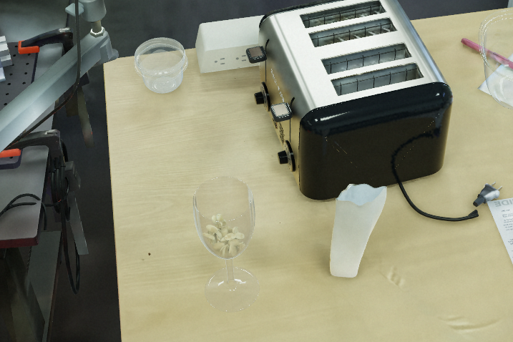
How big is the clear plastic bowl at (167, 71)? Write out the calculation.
Physical size ≈ 9.9 cm
Opposite edges: (160, 37), (160, 92)
Size in the image = 92 − 37 = 55 px
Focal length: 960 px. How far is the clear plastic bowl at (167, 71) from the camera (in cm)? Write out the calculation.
Distance = focal length × physical size / size in the image = 960 × 9.9 / 55 = 172.8 cm
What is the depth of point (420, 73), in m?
1.464
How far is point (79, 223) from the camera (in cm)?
166.5
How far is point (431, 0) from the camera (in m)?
3.056
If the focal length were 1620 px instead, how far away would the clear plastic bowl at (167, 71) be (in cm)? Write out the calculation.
Distance = focal length × physical size / size in the image = 1620 × 9.9 / 55 = 291.6 cm
